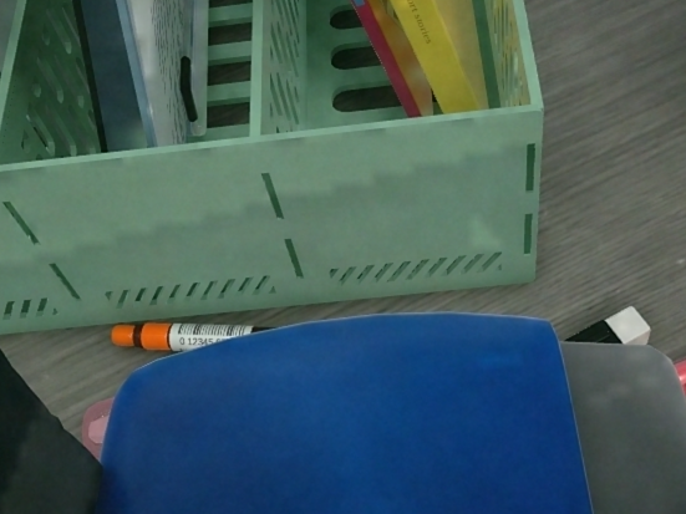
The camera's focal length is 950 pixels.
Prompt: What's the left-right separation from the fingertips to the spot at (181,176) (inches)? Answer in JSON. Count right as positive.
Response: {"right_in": -2.3}

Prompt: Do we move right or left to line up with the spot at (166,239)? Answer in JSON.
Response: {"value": "left"}

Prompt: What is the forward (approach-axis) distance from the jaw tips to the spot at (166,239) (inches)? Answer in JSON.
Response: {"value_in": 8.6}

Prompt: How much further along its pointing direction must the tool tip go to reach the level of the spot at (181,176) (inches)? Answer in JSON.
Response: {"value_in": 7.8}

